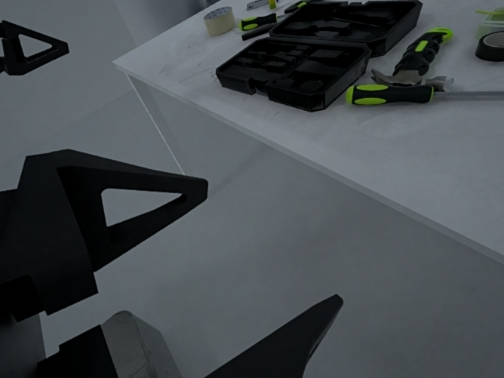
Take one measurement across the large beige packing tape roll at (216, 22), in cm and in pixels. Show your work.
Real span ≈ 8.3 cm
Edge pixels: (205, 26), (233, 17)
Span in pixels = √((233 − 205)² + (26 − 17)²) = 29 px
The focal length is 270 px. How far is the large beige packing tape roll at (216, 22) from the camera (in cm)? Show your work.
Distance = focal length × real span / span in pixels = 270 × 8.3 / 29 = 77.3 cm
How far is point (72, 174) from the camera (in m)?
0.116
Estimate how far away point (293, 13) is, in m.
0.614
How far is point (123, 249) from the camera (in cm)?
15.2
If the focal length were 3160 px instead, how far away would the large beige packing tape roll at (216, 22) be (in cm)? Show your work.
Distance = focal length × real span / span in pixels = 3160 × 8.3 / 29 = 904.4 cm
